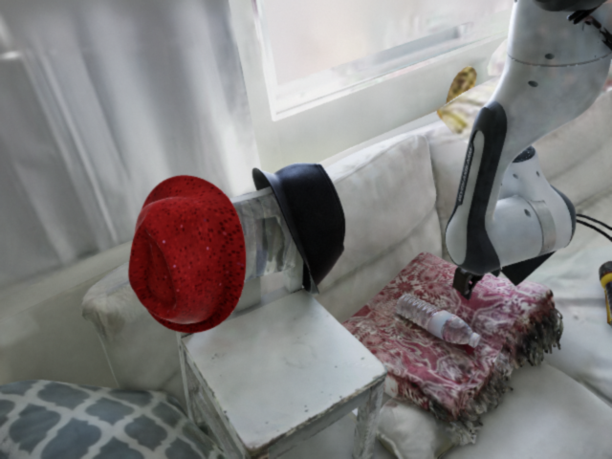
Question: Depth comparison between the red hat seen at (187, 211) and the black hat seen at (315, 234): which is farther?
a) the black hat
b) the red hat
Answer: a) the black hat

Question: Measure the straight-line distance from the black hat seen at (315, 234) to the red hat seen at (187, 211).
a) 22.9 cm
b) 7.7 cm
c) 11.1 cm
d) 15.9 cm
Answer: a) 22.9 cm

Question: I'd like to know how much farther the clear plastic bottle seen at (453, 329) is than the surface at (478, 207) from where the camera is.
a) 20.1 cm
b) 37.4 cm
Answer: b) 37.4 cm

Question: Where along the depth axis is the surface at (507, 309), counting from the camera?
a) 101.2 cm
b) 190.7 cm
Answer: a) 101.2 cm

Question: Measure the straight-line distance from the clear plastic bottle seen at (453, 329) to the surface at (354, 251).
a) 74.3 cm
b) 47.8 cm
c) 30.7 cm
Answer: c) 30.7 cm

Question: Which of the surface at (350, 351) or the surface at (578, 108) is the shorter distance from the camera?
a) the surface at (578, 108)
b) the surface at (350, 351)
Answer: a) the surface at (578, 108)

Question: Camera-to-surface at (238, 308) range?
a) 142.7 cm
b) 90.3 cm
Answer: b) 90.3 cm

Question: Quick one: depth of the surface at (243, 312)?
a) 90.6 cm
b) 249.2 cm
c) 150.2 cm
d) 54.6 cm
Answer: a) 90.6 cm

